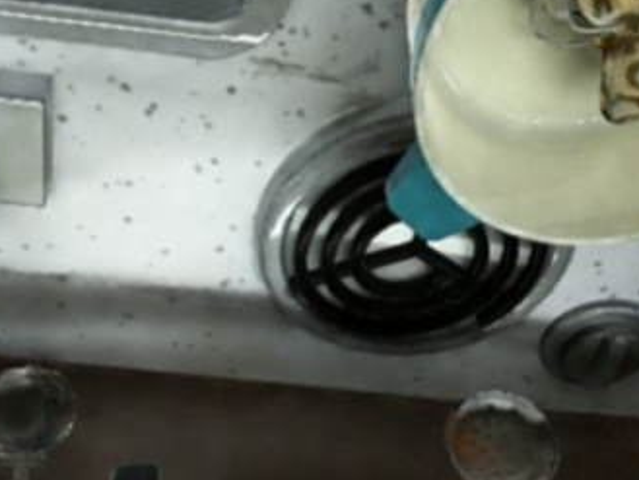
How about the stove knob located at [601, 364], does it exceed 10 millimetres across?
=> yes
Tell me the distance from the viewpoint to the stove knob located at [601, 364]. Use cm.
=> 48.2
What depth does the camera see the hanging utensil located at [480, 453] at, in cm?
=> 43.9
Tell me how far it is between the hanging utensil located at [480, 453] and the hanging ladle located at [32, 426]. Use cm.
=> 18.4
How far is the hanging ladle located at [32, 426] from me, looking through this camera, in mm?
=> 429
